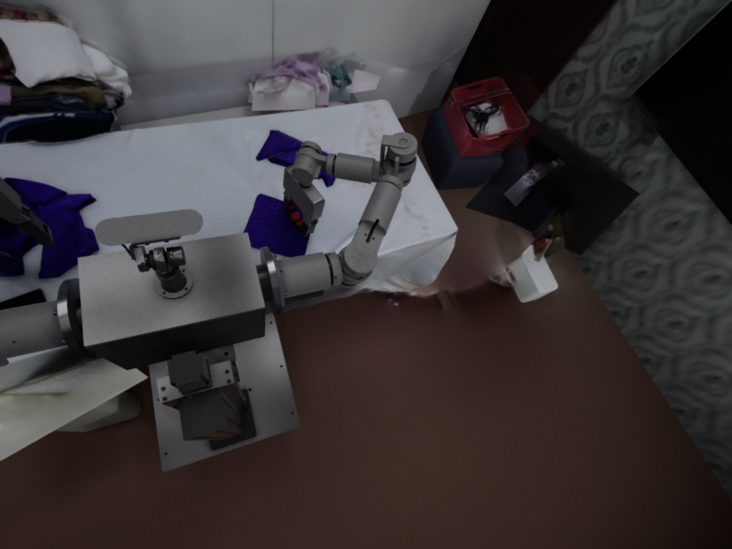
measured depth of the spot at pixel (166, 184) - 1.44 m.
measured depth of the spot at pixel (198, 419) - 0.75 m.
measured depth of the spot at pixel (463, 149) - 2.45 m.
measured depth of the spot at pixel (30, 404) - 1.23 m.
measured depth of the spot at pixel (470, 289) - 2.51 m.
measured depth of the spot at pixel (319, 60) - 2.17 m.
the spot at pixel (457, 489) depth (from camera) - 1.99 m.
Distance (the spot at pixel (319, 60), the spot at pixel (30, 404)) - 2.08 m.
